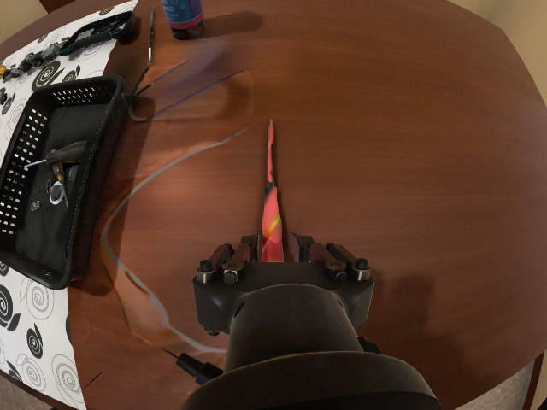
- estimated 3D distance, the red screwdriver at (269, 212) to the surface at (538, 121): 65.7 cm
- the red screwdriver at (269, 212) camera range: 23.3 cm
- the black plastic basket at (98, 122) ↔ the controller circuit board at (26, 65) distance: 37.7 cm
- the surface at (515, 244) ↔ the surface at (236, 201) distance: 41.8 cm
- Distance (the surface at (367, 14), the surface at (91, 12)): 57.7 cm
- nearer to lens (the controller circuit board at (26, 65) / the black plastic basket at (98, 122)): The black plastic basket
